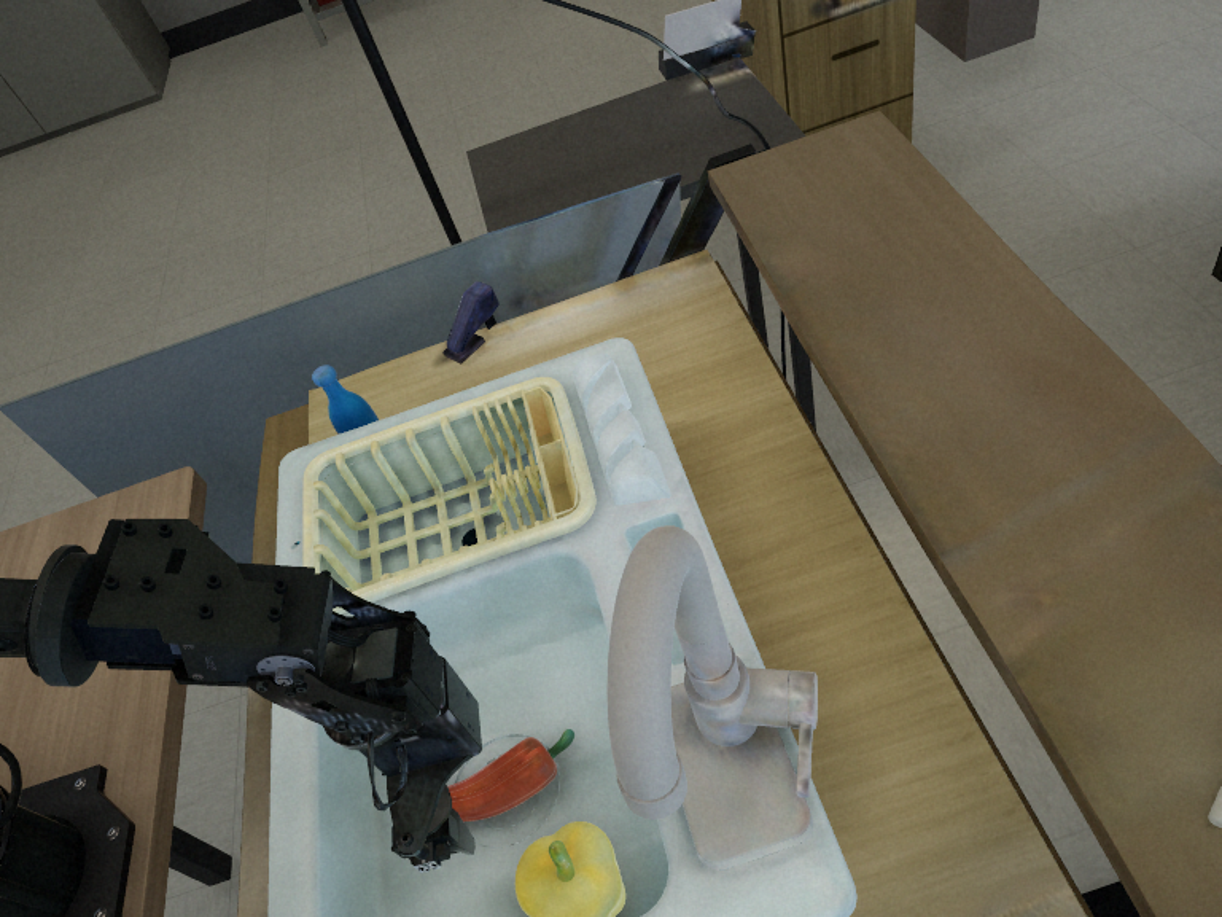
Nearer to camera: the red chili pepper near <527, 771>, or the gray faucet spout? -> the gray faucet spout
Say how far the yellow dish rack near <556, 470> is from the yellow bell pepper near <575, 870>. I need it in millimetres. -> roughly 249 mm
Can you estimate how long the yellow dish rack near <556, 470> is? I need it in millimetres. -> roughly 185 mm
